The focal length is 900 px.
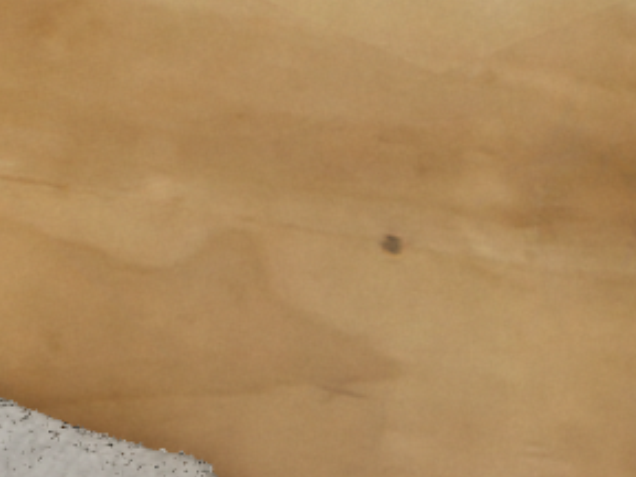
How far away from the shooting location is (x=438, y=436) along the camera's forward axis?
0.234m

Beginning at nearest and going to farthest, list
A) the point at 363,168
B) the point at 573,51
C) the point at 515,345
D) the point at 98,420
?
the point at 98,420 < the point at 515,345 < the point at 363,168 < the point at 573,51

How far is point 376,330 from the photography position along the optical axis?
0.248 metres

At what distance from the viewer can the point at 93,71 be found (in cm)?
28.3

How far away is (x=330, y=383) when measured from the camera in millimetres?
239

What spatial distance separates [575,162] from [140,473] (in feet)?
0.533

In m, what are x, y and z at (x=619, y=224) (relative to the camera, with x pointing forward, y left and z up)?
(0.273, -0.089, 0.004)

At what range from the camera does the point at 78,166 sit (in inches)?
10.42

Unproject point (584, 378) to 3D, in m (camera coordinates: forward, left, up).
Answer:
(0.247, -0.071, -0.038)

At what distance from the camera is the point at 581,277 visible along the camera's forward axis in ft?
0.861

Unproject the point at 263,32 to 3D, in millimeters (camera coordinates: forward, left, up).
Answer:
(298, 18, 68)

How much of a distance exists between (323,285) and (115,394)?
6.4cm

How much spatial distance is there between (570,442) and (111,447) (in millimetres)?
117

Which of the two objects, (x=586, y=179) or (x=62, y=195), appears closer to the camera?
(x=62, y=195)

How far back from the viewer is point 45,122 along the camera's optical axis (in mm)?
271

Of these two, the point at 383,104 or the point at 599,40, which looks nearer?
the point at 383,104

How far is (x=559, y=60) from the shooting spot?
0.303 meters

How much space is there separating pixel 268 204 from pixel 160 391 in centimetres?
6.5

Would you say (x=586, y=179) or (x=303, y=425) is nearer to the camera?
(x=303, y=425)

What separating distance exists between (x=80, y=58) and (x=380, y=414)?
0.147 m

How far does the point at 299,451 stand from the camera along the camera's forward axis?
0.229 m

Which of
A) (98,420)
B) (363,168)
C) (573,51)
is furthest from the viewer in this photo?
(573,51)

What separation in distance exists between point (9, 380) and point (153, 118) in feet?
0.303
